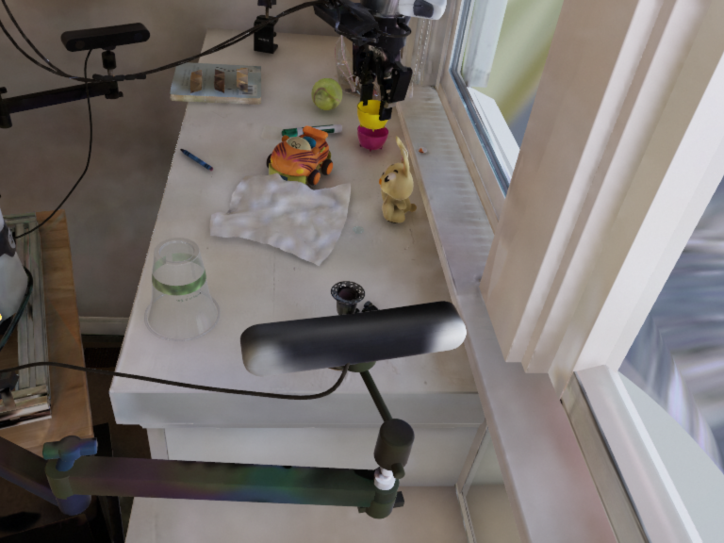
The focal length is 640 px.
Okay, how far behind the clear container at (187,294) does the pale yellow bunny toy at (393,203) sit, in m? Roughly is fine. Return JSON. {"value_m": 0.25}
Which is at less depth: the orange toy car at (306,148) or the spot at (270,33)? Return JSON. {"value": "orange toy car at (306,148)"}
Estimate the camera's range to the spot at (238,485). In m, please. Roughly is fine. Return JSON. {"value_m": 0.49}
